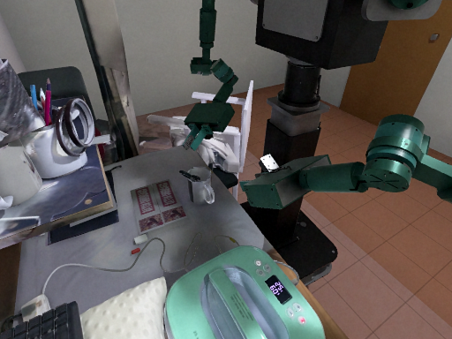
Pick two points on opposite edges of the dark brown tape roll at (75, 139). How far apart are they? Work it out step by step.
Actual size ≈ 9.0 cm
Opposite edges: (79, 99), (79, 147)
Size in pixels = 147 - 99 = 48 px
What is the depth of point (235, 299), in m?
0.479
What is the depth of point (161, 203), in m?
0.854
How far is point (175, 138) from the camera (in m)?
1.468
